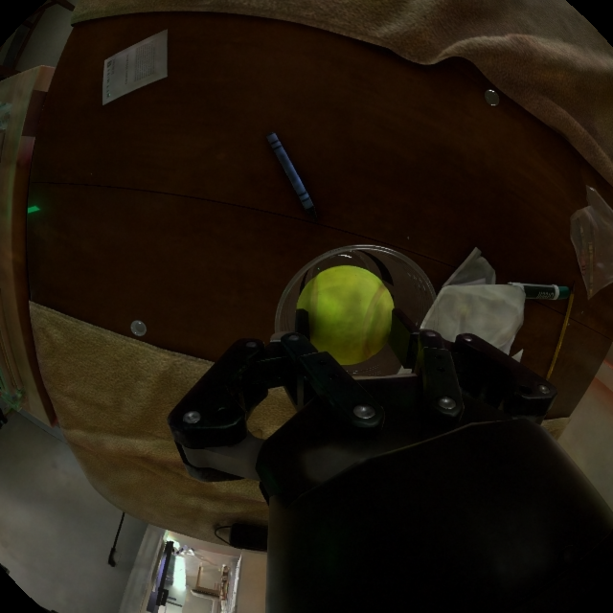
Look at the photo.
How far is the thin yellow stick beyond where the jaws currently end, along the gripper axis? (in m) Answer in JSON. Answer: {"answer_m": 0.087}
How far is the thin yellow stick laterally from where the fingertips are? (in m) Answer in JSON. Use signs: + is right. Answer: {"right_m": 0.359}
how much left or right till im lined up with the small white printed packet
(in m) Answer in JSON. Count right as positive. Answer: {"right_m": -0.211}
Relative to the gripper's current aim, how far over and up or down is the blue crayon? (in m) Answer in JSON. Positive means right and up. Answer: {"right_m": -0.032, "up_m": 0.090}
I need the approach-axis distance from the fingertips to the small white printed packet. (in m) Answer in JSON. Answer: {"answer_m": 0.083}
How far forward of the tool tip is the blue crayon, along the tool axis? (in m) Answer in JSON. Answer: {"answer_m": 0.083}
